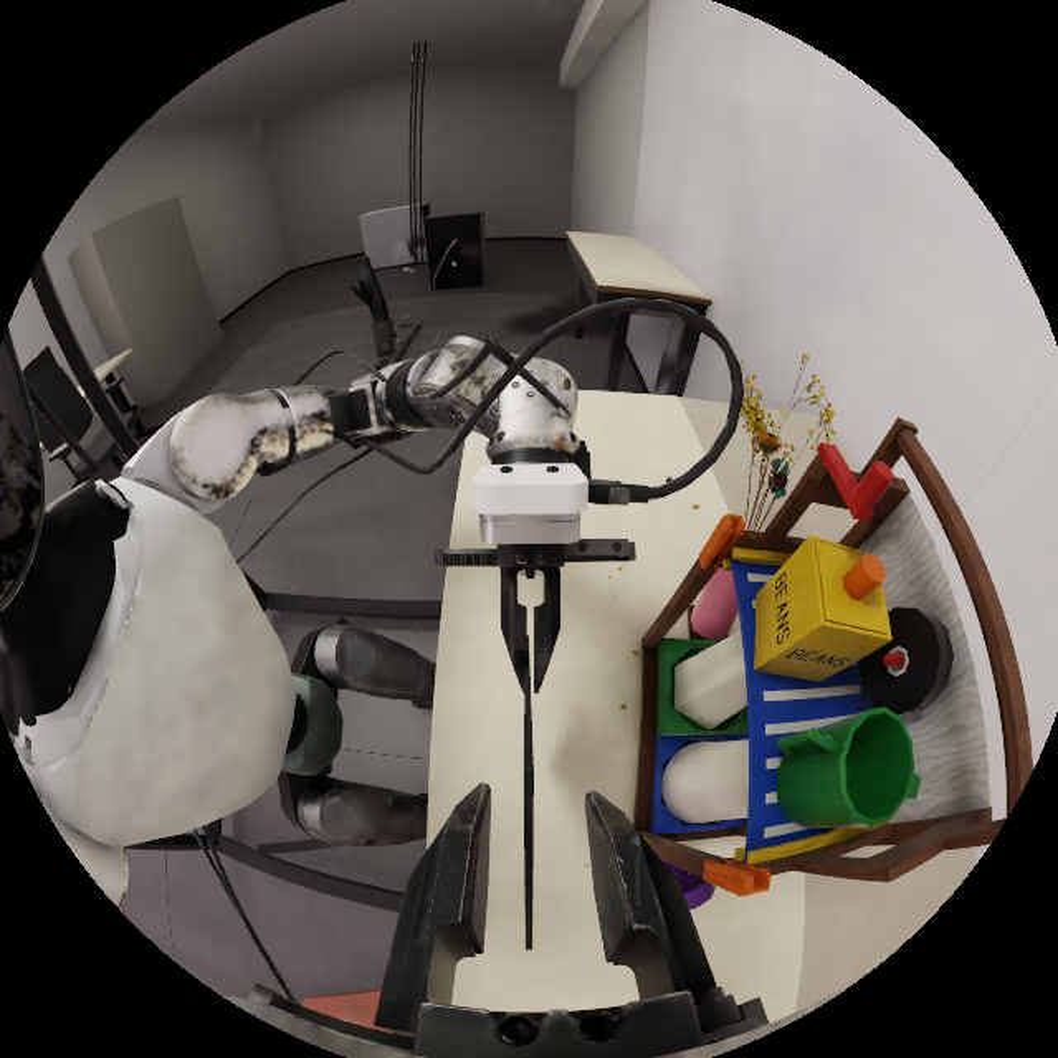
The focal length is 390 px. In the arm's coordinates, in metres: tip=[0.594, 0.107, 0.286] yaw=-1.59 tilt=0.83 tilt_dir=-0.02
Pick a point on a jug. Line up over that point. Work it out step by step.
Jug: pixel (819, 762)
Spot straight below the gripper: (529, 783)
Error right in the image ~ 0.133 m
Error up in the image ~ -0.007 m, ignoring height (the point only appears above the landing spot because of the viewpoint)
Image right, in the arm's axes = (cos(yaw), sin(yaw)) = (cos(-1.59), sin(-1.59)) = (-0.019, -1.000)
Image up, in the arm's axes = (-sin(yaw), cos(yaw)) = (1.000, -0.019)
Move = error right * image right + error up * image up = 0.133 * (-0.019, -1.000) + (-0.007) * (1.000, -0.019) = (-0.010, -0.133) m
Target = tip + move = (0.594, 0.107) + (-0.010, -0.133) = (0.584, -0.026) m
Length of the move = sqrt((-0.010)**2 + (-0.133)**2) = 0.133 m
Lined up to begin with (within 0.02 m)? 0.133 >= 0.02, so no
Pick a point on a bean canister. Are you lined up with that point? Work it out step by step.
Bean canister: pixel (786, 610)
Spot straight below the gripper: (529, 783)
Error right in the image ~ 0.135 m
Error up in the image ~ 0.075 m
Image right, in the arm's axes = (cos(yaw), sin(yaw)) = (cos(-1.59), sin(-1.59)) = (-0.019, -1.000)
Image up, in the arm's axes = (-sin(yaw), cos(yaw)) = (1.000, -0.019)
Move = error right * image right + error up * image up = 0.135 * (-0.019, -1.000) + 0.075 * (1.000, -0.019) = (0.072, -0.136) m
Target = tip + move = (0.594, 0.107) + (0.072, -0.136) = (0.666, -0.029) m
Length of the move = sqrt(0.072**2 + (-0.136)**2) = 0.154 m
Lined up (within 0.02 m)? 0.154 >= 0.02, so no
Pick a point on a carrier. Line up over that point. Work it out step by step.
Carrier: pixel (880, 505)
Spot straight below the gripper: (529, 783)
Error right in the image ~ 0.221 m
Error up in the image ~ 0.123 m
Image right, in the arm's axes = (cos(yaw), sin(yaw)) = (cos(-1.59), sin(-1.59)) = (-0.019, -1.000)
Image up, in the arm's axes = (-sin(yaw), cos(yaw)) = (1.000, -0.019)
Move = error right * image right + error up * image up = 0.221 * (-0.019, -1.000) + 0.123 * (1.000, -0.019) = (0.119, -0.223) m
Target = tip + move = (0.594, 0.107) + (0.119, -0.223) = (0.713, -0.116) m
Length of the move = sqrt(0.119**2 + (-0.223)**2) = 0.253 m
Lined up to begin with (within 0.02 m)? 0.253 >= 0.02, so no
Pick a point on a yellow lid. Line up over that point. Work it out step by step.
Yellow lid: pixel (847, 569)
Spot straight below the gripper: (529, 783)
Error right in the image ~ 0.161 m
Error up in the image ~ 0.081 m
Image right, in the arm's axes = (cos(yaw), sin(yaw)) = (cos(-1.59), sin(-1.59)) = (-0.019, -1.000)
Image up, in the arm's axes = (-sin(yaw), cos(yaw)) = (1.000, -0.019)
Move = error right * image right + error up * image up = 0.161 * (-0.019, -1.000) + 0.081 * (1.000, -0.019) = (0.078, -0.163) m
Target = tip + move = (0.594, 0.107) + (0.078, -0.163) = (0.672, -0.056) m
Length of the move = sqrt(0.078**2 + (-0.163)**2) = 0.181 m
Lined up to begin with (within 0.02 m)? 0.181 >= 0.02, so no
